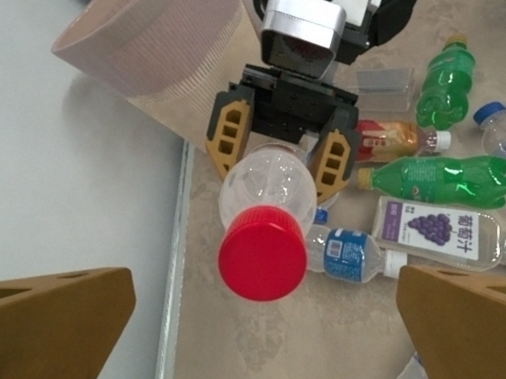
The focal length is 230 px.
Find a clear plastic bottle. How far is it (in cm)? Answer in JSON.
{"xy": [266, 177], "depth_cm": 11.0}
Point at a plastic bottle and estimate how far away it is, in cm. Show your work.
Pixel: (458, 226)
Opposite edges: (444, 262), (455, 207)
Span in pixels = √((455 − 444)² + (262 − 207)²) = 56 px
Actual span ≈ 6.4 cm
Distance = focal length × actual span / span in pixels = 230 × 6.4 / 56 = 26.3 cm
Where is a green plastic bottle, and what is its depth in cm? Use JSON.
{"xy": [438, 96], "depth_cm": 30.6}
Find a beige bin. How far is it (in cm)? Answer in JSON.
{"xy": [195, 116], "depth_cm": 36.8}
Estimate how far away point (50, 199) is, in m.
0.356
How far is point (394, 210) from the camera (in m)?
0.287
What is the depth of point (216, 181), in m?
0.503
